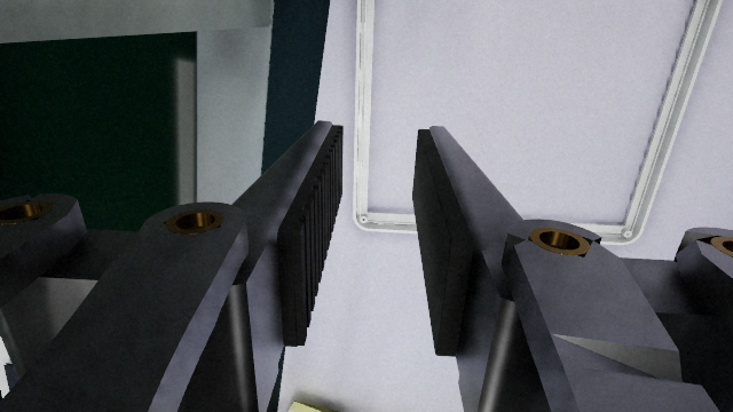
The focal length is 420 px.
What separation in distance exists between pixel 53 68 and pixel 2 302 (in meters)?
0.271

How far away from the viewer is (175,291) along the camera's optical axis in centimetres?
3.4

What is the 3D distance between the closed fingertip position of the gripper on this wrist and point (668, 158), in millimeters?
195

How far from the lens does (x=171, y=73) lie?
0.242 metres

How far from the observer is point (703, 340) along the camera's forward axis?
0.042 metres

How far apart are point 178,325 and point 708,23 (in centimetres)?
26.3

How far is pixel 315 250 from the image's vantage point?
0.235 feet

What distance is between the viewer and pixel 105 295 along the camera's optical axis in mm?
33

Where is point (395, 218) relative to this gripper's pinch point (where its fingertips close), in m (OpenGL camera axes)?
(0.015, -0.019, -0.141)

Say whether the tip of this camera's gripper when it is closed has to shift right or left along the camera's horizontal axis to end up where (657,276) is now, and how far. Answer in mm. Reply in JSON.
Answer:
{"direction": "right", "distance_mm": 30}

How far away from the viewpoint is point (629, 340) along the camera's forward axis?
1.19 inches

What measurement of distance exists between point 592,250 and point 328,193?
0.053m

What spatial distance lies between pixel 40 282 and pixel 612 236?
27.8 cm

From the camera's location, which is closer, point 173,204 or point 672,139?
point 672,139

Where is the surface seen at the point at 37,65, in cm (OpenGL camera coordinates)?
(-19.3, 8.2, -24.4)

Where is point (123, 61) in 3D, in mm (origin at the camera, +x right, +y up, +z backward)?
(-140, 84, -240)

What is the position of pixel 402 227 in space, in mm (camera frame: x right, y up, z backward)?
(22, -13, -256)

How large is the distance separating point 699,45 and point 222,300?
25.8cm

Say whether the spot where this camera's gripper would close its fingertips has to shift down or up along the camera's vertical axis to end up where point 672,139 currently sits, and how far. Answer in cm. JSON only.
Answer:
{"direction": "up", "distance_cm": 2.4}

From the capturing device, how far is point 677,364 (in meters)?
0.029

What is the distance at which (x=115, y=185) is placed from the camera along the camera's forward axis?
0.273m

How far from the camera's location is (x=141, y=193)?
0.901 feet

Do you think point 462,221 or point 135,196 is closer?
point 462,221

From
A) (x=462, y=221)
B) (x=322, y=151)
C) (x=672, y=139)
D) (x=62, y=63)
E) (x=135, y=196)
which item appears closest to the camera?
(x=462, y=221)

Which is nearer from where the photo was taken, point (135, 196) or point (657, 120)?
point (657, 120)

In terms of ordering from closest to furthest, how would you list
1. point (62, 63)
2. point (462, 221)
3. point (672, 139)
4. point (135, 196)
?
point (462, 221) → point (672, 139) → point (62, 63) → point (135, 196)

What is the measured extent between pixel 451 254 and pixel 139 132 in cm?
25.8
